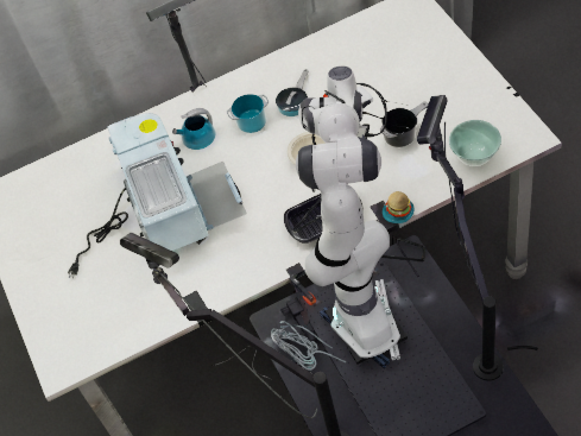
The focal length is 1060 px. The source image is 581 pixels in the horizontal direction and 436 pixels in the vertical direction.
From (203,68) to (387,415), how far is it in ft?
5.406

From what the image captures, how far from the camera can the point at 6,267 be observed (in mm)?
3524

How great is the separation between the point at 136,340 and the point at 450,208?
160.1cm

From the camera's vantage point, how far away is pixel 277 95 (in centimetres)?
375.0

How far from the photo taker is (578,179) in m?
4.336

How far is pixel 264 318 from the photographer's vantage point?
10.895 feet

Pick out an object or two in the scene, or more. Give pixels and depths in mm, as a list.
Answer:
- large mint green bowl [472, 145]: 3533 mm
- teal kettle [204, 132]: 3668 mm
- light blue toaster oven [189, 225]: 3364 mm
- cookware [284, 101]: 3720 mm
- black saucepan [400, 124]: 3629 mm

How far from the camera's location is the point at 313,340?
3220 mm

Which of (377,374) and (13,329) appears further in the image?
(13,329)

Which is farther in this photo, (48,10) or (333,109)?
(48,10)

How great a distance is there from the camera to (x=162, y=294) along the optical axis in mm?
3377

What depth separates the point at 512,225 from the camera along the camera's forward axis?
383.3 centimetres

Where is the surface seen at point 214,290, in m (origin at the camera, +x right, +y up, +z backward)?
(-0.240, -0.229, -3.357)

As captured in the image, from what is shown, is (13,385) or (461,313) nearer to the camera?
(461,313)

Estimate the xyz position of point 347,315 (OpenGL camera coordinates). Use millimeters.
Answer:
(167, -285, -3117)

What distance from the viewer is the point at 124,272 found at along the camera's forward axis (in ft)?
11.304

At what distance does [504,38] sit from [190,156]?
6.061 ft

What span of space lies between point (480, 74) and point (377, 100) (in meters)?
0.372
